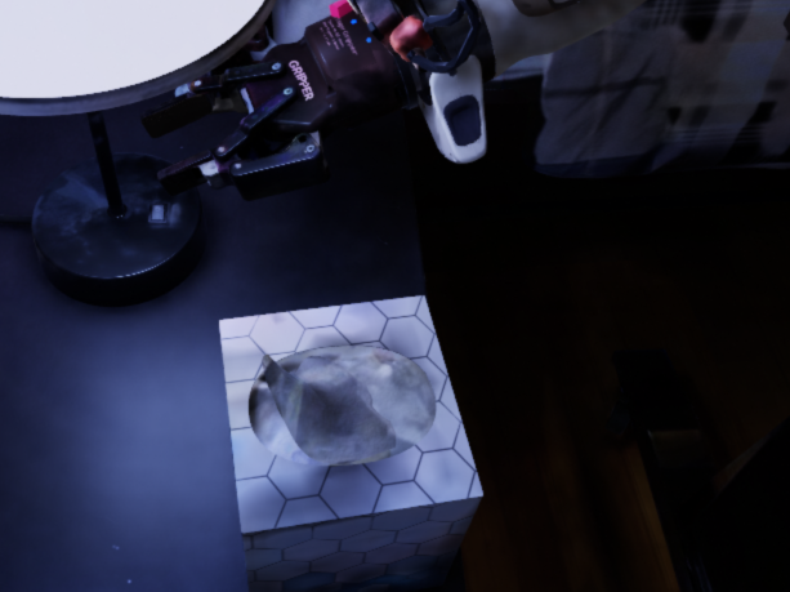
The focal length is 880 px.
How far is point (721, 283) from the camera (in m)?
1.462
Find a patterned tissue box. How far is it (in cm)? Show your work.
Location: (405, 497)
Opposite edges: (233, 463), (466, 437)
Size in the image = sqrt((466 - 233)^2 + (463 - 437)^2) = 234 px
Physical size: about 10.9 cm
Distance = focal length * physical size / size in the image = 880 * 10.9 / 234 = 41.0 cm
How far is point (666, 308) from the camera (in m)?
1.425
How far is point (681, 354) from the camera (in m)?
1.371
